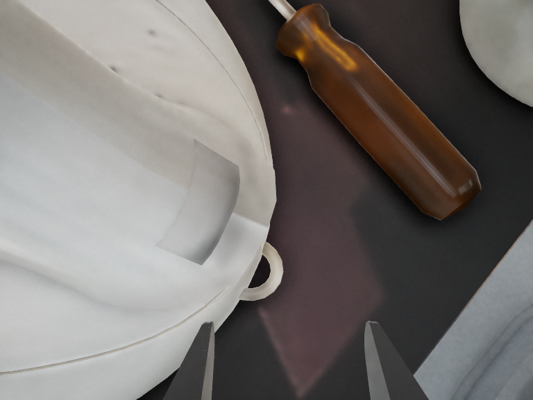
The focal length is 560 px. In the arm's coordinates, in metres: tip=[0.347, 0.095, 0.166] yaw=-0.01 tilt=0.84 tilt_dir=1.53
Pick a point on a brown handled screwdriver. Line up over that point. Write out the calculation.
Brown handled screwdriver: at (426, 170)
Going straight down, the gripper lands at: (264, 330)
Gap right in the image ≈ 0.055 m
Gap up in the image ≈ 0.055 m
Image right, in the arm's axes = (cos(yaw), sin(yaw)) = (cos(-0.01), sin(-0.01)) = (1.000, -0.010)
Image up, in the arm's axes = (-sin(yaw), cos(yaw)) = (0.010, 1.000)
Move = gap right × image right + gap up × image up = 0.055 × (1.000, -0.010) + 0.055 × (0.010, 1.000) = (0.056, 0.054) m
Target = tip + move = (0.347, 0.095) + (0.056, 0.054) = (0.403, 0.149) m
Distance to move = √(0.056² + 0.054²) = 0.078 m
Lined up before the move (within 0.02 m)? 0.078 ≥ 0.02, so no
